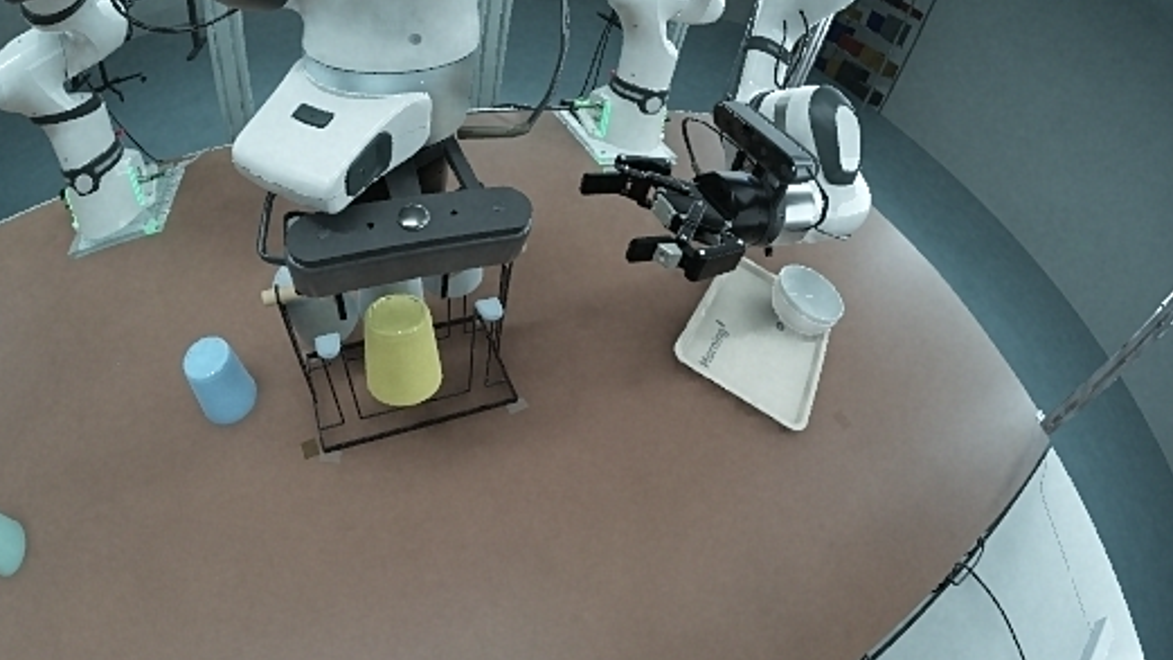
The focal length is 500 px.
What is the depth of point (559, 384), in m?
0.60
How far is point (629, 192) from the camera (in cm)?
44.4
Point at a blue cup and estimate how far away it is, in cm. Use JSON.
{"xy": [215, 361], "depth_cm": 44.4}
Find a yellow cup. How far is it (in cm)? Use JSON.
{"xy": [392, 350], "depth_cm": 40.6}
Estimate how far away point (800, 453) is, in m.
0.60
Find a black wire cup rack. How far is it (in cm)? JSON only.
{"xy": [323, 345], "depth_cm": 38.7}
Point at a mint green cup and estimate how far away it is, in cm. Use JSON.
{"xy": [16, 534], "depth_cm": 31.5}
